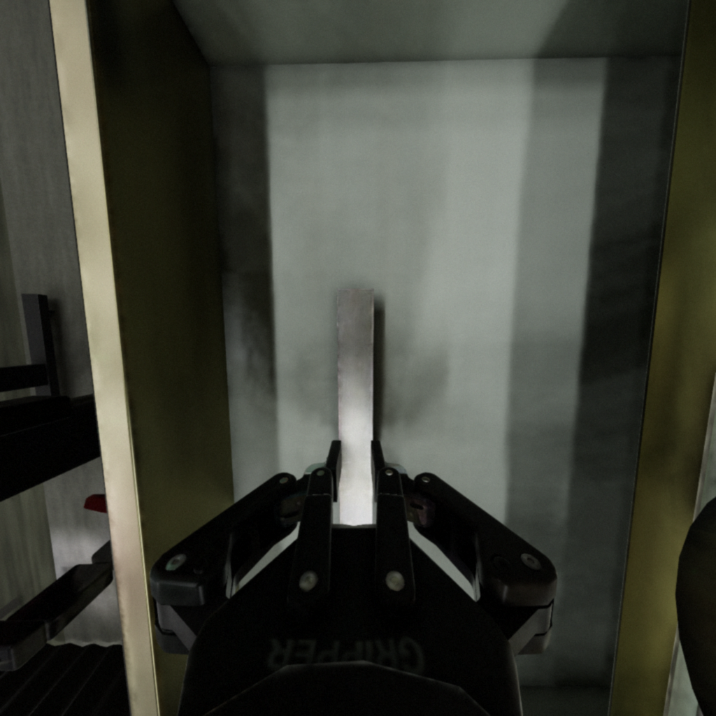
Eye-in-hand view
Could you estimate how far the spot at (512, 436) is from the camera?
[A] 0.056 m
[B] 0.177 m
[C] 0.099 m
B
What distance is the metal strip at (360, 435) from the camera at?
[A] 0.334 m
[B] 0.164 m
B
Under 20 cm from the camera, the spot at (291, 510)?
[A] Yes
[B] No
A
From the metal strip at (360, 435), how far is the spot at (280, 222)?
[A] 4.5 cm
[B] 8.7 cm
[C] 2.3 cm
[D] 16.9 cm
D
